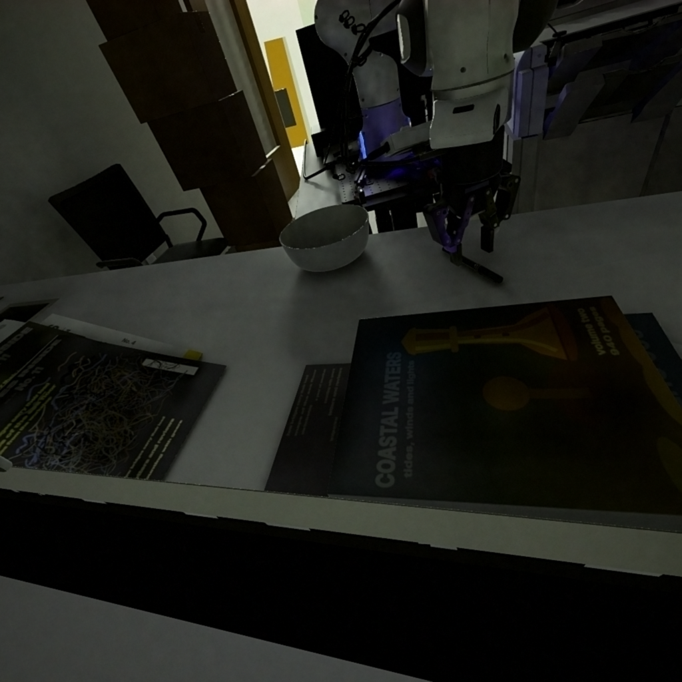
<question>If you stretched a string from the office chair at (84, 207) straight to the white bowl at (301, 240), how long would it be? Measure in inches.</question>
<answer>58.1</answer>
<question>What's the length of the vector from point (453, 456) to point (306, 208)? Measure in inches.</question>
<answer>37.9</answer>
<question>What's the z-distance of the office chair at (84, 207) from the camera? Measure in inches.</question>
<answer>63.1</answer>
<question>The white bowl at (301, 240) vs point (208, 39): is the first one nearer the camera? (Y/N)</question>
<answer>Y</answer>
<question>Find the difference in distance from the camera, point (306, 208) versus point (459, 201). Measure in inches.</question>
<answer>23.5</answer>
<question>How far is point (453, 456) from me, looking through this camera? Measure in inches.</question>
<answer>9.8</answer>
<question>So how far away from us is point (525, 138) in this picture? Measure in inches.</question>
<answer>46.9</answer>
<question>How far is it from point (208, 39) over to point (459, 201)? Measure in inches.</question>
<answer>67.1</answer>
